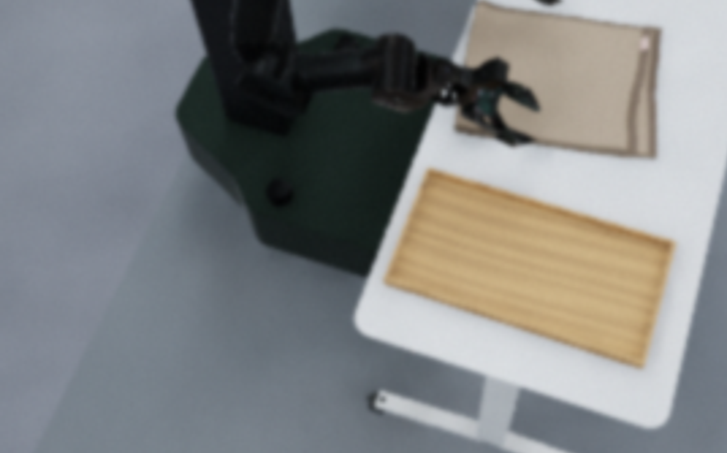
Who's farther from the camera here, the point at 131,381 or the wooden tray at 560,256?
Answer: That would be the point at 131,381.
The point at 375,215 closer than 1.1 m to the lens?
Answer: No.
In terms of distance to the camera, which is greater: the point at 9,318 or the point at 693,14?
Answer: The point at 9,318, I'd say.
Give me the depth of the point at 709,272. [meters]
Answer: The depth is 2.85 m.
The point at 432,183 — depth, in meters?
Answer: Somewhere near 2.10 m.
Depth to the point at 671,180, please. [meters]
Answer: Its depth is about 2.08 m.
